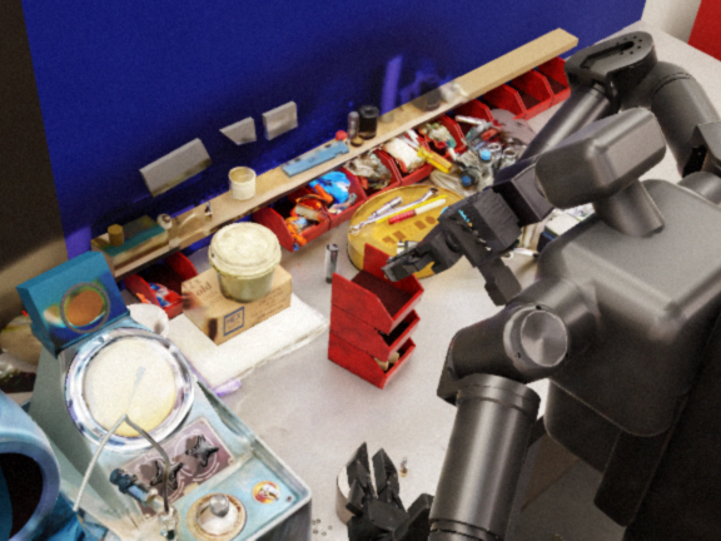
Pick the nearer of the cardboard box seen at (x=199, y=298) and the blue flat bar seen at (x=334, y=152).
the cardboard box
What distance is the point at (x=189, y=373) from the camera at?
1.62 m
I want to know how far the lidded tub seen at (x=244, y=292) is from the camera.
1.85 m
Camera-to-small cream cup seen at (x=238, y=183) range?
2.02 m
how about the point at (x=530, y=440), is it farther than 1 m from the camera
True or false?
true
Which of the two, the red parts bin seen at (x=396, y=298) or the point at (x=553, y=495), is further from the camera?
the point at (x=553, y=495)
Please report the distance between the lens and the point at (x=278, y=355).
1.93 m
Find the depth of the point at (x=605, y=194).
1.22 m
